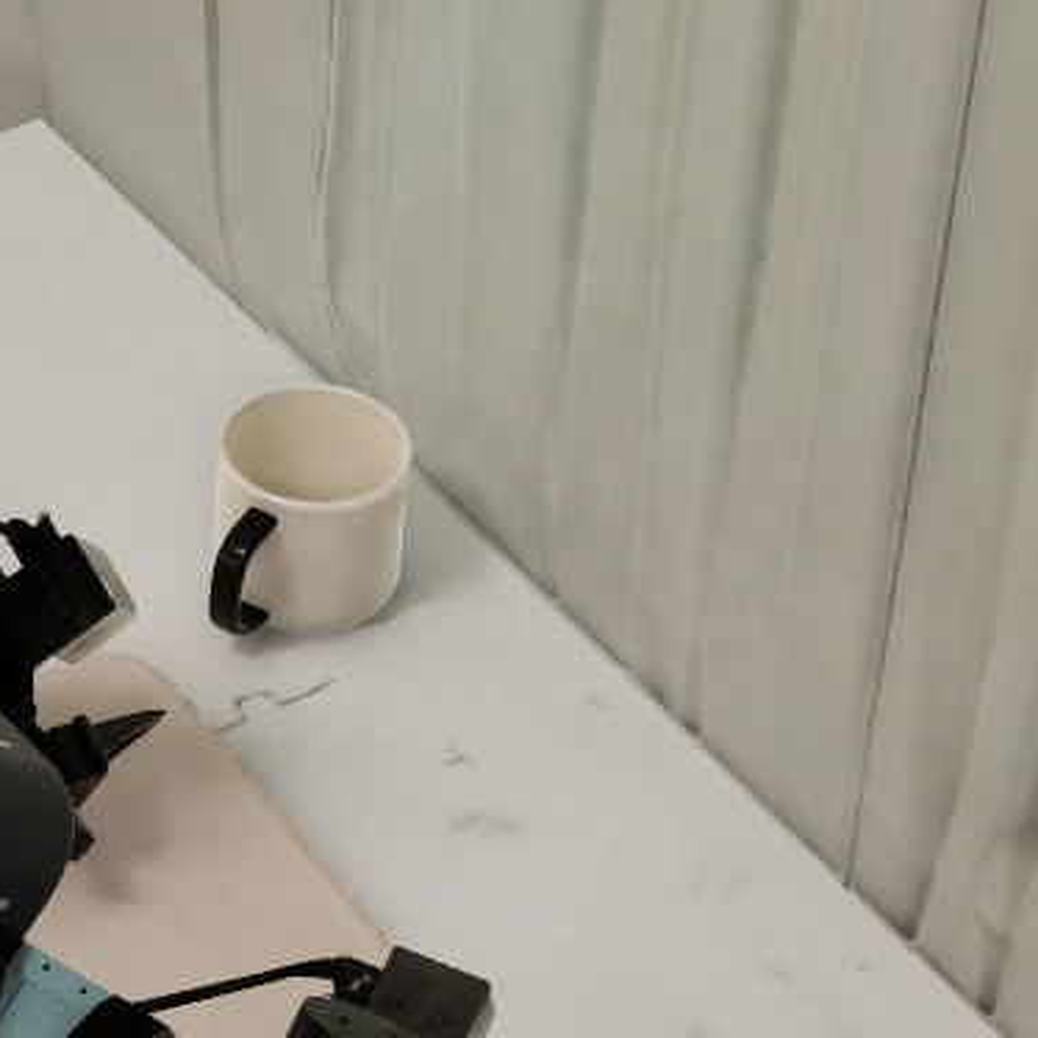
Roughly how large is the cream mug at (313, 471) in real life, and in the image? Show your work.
Real size: about 12.2 cm
Opposite edges: (305, 632), (318, 383)
Size in the image = sqrt((318 - 305)^2 + (632 - 383)^2) = 249 px
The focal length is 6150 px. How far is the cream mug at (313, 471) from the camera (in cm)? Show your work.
Depth = focal length * real size / size in the image = 6150 * 12.2 / 249 = 301.3 cm
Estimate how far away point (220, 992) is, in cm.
234.6
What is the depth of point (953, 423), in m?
2.658
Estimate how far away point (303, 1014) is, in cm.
227.8
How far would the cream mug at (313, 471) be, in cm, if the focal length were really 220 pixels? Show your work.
Depth = focal length * real size / size in the image = 220 * 12.2 / 249 = 10.8 cm
